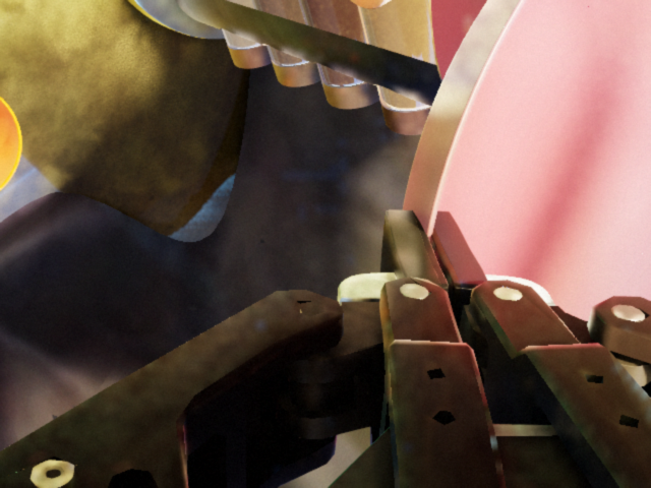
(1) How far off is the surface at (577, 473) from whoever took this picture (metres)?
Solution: 0.093m.
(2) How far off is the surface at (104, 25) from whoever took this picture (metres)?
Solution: 0.547m.
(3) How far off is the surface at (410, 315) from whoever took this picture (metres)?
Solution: 0.119m.
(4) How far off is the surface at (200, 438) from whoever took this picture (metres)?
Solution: 0.100m.
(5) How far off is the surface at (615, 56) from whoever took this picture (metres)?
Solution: 0.203m.
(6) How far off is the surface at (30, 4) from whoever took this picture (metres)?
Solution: 0.512m.
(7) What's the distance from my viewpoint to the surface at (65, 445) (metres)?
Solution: 0.089m.
